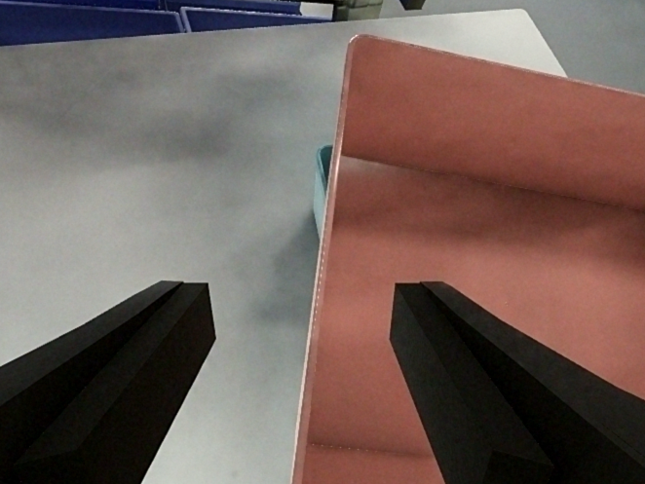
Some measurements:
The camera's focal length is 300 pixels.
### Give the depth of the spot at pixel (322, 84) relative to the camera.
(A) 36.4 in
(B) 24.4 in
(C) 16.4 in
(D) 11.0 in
C

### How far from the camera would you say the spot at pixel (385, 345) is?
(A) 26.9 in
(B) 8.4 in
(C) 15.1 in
B

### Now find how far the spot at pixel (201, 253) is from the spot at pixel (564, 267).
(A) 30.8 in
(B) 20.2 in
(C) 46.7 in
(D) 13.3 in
D

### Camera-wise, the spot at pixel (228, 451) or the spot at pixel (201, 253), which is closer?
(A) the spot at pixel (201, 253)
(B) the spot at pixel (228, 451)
B

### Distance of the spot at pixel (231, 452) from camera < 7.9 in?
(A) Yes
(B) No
B

